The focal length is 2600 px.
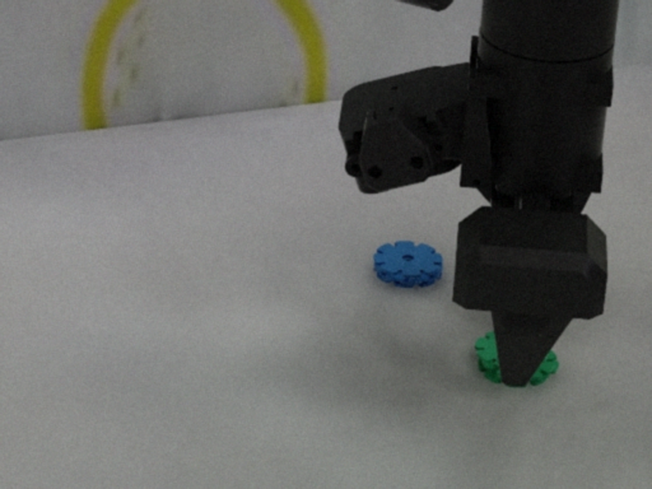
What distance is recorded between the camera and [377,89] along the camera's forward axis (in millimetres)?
1129

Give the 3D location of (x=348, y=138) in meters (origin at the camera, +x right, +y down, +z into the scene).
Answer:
(0.009, -0.045, 1.095)

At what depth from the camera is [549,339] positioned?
112.2 cm

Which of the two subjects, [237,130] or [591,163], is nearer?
[591,163]

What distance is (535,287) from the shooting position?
3.442 ft

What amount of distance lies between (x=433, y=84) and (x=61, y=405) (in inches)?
8.41

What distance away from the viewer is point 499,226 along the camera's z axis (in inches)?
41.83

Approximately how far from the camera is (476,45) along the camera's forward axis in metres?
1.114

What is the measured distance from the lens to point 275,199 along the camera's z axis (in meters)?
1.309

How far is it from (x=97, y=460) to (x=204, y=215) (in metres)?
0.222

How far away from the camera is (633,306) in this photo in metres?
1.234

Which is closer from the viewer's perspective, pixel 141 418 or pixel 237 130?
pixel 141 418

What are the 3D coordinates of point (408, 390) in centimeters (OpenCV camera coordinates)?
(3.7, 6.5, 115.9)

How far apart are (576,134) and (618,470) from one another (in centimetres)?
14.6

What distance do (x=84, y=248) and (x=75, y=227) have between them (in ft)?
0.072

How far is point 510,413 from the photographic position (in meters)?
1.147

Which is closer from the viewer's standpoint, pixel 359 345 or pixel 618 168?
pixel 359 345
